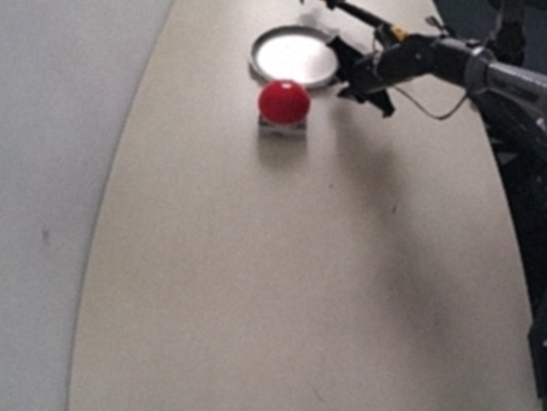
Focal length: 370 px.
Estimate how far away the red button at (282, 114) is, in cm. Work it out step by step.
Real size ~ 9.2 cm
Opposite edges: (281, 134), (286, 79)
Size in the image = sqrt((286 - 281)**2 + (134 - 79)**2) = 55 px
Distance from the camera = focal length * real size / size in the image = 370 * 9.2 / 55 = 61.9 cm
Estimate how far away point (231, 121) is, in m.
0.64
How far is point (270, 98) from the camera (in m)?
0.58
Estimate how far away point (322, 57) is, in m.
0.75
